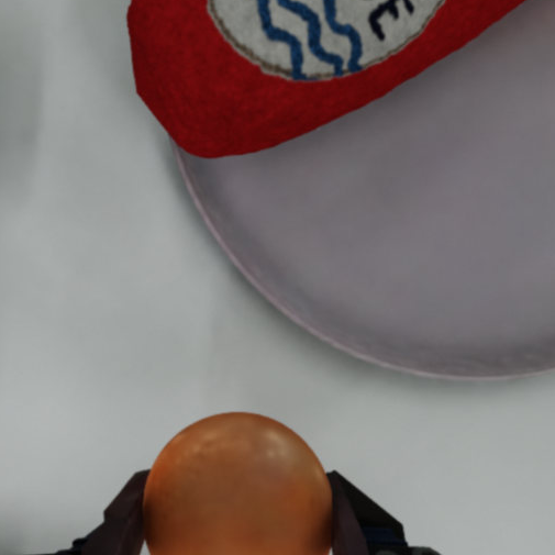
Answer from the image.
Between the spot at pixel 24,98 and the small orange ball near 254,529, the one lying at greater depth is the spot at pixel 24,98.
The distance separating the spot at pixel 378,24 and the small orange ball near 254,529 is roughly 5.7 inches.
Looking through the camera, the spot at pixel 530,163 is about 8.7 inches away.
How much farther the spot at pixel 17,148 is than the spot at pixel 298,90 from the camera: 2.4 inches.
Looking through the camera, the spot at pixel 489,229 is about 8.8 inches away.
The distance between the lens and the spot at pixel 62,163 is 8.1 inches.
